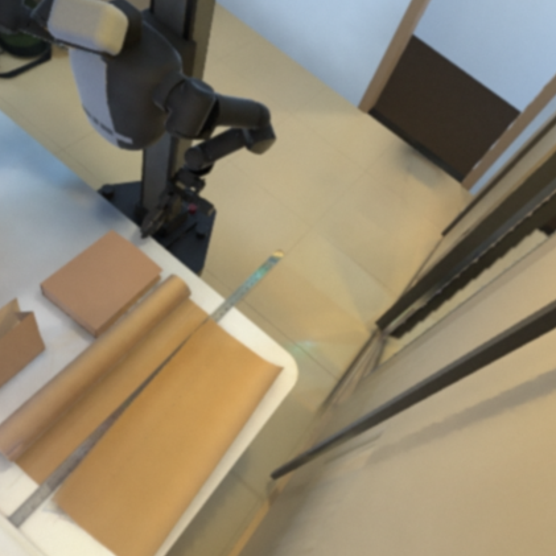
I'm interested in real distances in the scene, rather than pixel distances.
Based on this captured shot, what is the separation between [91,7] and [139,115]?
0.949 feet

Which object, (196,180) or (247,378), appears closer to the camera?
(247,378)

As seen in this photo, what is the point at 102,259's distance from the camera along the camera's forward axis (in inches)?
62.26

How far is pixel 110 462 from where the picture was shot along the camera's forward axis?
4.576 feet

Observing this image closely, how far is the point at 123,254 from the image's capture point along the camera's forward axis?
5.261ft

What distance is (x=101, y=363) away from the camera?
143.9cm

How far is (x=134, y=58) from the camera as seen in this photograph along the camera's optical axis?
1233 mm

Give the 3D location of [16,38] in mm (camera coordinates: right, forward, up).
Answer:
(-1400, 2759, 1284)

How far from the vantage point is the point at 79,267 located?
1.55 m

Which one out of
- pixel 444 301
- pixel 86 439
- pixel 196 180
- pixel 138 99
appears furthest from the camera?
pixel 444 301

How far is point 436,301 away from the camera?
77.41 inches

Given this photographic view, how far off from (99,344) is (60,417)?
8.06 inches

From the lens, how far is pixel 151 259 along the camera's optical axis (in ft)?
5.32

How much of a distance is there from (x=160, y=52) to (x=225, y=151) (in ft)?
1.38

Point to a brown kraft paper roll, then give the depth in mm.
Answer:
(111, 357), 1457 mm

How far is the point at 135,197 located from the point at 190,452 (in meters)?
1.25

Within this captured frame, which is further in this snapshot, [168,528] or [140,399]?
[140,399]

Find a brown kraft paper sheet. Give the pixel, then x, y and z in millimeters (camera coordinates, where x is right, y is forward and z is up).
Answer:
(219,388), at (-167, 1558, -320)

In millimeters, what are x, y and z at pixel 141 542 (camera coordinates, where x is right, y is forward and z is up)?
(-324, 1341, -633)
